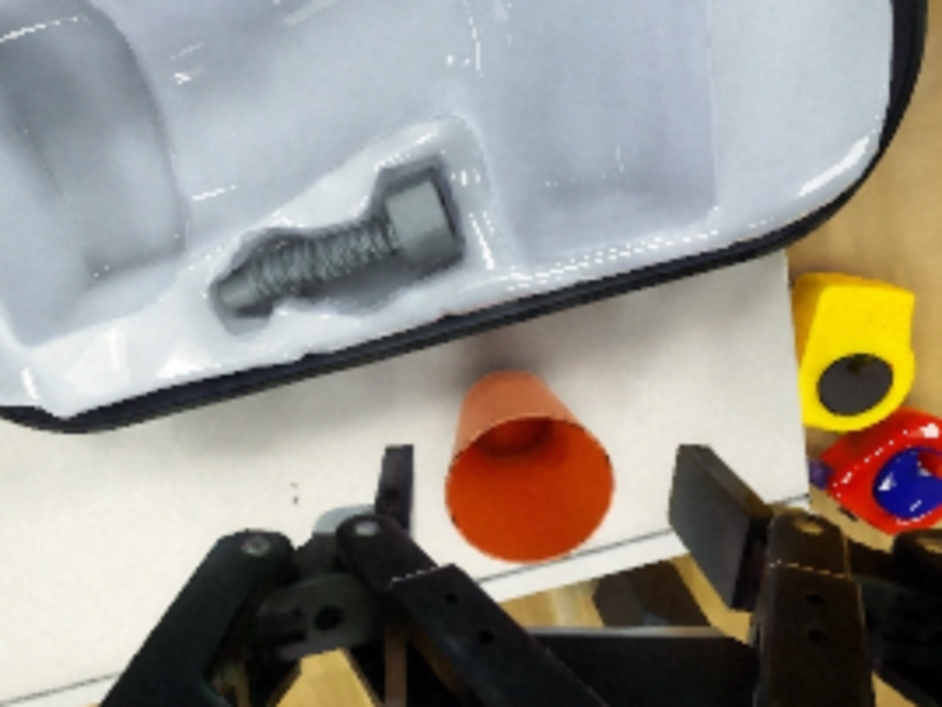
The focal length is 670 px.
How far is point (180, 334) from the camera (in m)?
0.145
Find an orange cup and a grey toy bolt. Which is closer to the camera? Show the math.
Orange cup: at (548, 498), depth ≈ 18.9 cm
Grey toy bolt: at (404, 215), depth ≈ 13.3 cm
Compare the depths: 13.3 < 18.9
Closer to the camera: grey toy bolt
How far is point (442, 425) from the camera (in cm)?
21.1
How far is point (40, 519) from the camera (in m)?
0.225
